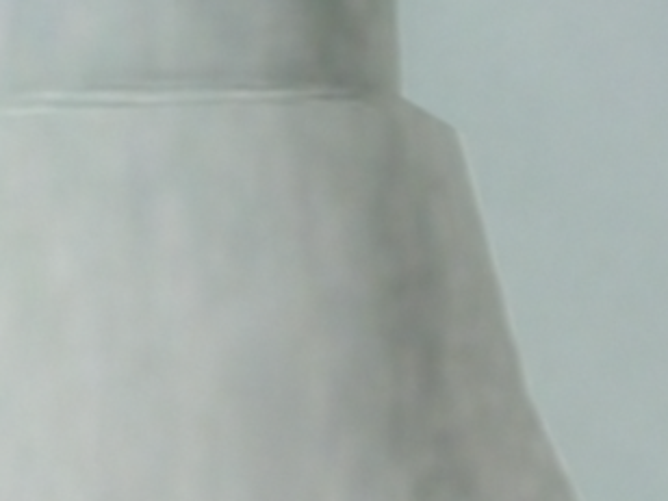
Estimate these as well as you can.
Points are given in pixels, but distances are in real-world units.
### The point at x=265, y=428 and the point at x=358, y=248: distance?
0.4 inches

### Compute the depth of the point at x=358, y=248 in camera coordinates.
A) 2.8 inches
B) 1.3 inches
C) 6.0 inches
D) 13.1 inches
A

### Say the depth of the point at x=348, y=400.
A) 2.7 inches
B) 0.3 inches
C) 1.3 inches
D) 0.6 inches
A

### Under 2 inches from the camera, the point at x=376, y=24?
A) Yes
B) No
B

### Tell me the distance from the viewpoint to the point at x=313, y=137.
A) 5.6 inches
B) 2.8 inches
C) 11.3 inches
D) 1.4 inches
B

